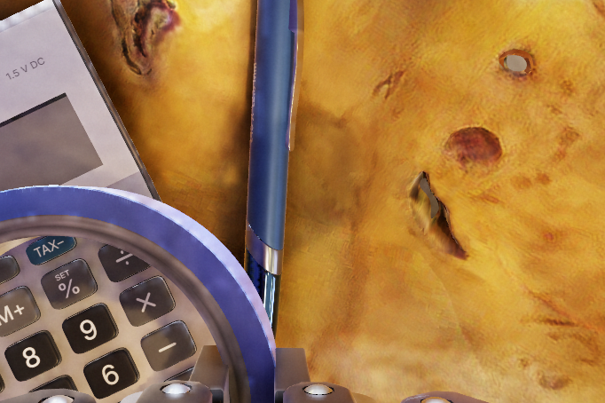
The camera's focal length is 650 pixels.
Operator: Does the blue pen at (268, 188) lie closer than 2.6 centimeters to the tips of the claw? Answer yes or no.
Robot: no
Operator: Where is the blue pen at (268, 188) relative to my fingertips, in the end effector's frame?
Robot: 0.3 centimeters to the right, 4.8 centimeters up, 3.2 centimeters forward
